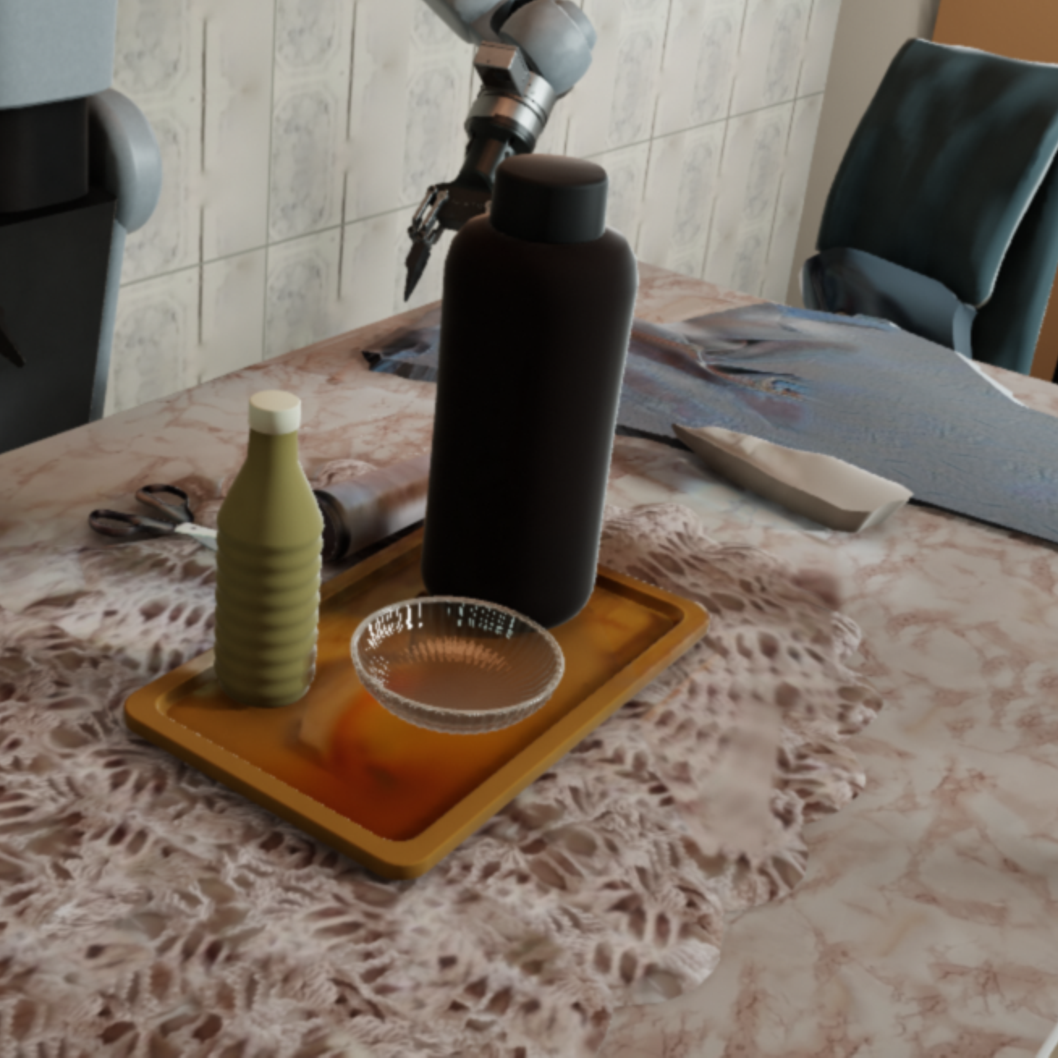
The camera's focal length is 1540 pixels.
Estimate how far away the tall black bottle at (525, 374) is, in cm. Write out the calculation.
True size ≈ 22.6 cm
Edges: (492, 603), (545, 244)
Size in the image = √((545 - 492)² + (603 - 244)²) = 363 px
Distance from the camera = focal length · true size / size in the image = 1540 · 22.6 / 363 = 95.9 cm
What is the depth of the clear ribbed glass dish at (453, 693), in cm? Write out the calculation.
True size ≈ 12.2 cm
Edges: (354, 665), (564, 665)
Size in the image = 564 - 354 = 210 px
Distance from the camera = focal length · true size / size in the image = 1540 · 12.2 / 210 = 89.5 cm
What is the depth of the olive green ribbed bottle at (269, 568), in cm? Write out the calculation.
True size ≈ 5.7 cm
Edges: (217, 566), (320, 570)
Size in the image = √((320 - 217)² + (570 - 566)²) = 103 px
Distance from the camera = focal length · true size / size in the image = 1540 · 5.7 / 103 = 85.2 cm
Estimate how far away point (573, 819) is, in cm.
82.0
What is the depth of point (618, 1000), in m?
0.708
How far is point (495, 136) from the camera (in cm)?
151.4
